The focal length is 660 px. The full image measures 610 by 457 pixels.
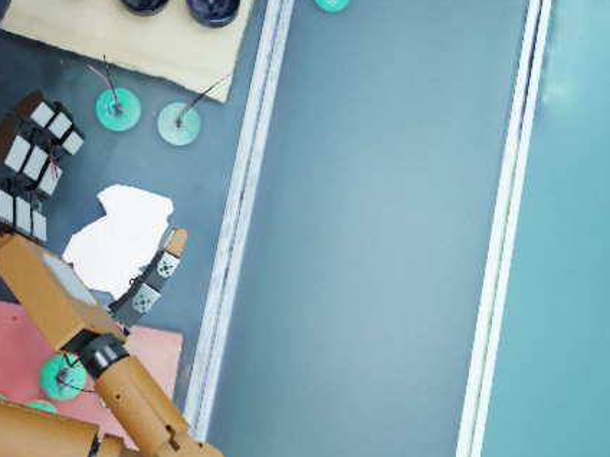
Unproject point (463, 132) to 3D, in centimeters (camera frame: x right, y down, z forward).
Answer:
(24.1, -14.6, 102.2)

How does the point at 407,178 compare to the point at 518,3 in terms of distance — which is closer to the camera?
the point at 407,178

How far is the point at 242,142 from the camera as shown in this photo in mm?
930

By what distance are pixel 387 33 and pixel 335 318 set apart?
43.3 centimetres

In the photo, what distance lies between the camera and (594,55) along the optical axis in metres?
1.082

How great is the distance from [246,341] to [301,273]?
0.123m

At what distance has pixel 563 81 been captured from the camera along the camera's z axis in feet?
3.495

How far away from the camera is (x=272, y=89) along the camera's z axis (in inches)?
37.25

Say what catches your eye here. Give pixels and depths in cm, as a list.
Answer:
- green disc (176, 128): 90.7 cm
- dark round container (202, 7): 92.3 cm
- silver conveyor rail (233, 237): 92.4 cm

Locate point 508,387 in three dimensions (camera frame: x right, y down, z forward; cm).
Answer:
(30.4, 23.8, 100.7)

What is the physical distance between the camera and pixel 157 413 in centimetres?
60.1

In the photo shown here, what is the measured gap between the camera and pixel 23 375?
32.96 inches

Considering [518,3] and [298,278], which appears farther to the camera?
[518,3]

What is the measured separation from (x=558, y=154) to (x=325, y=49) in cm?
40.1

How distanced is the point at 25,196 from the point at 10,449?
11.02 inches

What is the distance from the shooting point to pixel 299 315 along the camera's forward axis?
941 mm

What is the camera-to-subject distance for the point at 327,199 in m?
0.962

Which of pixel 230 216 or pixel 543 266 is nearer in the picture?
pixel 230 216
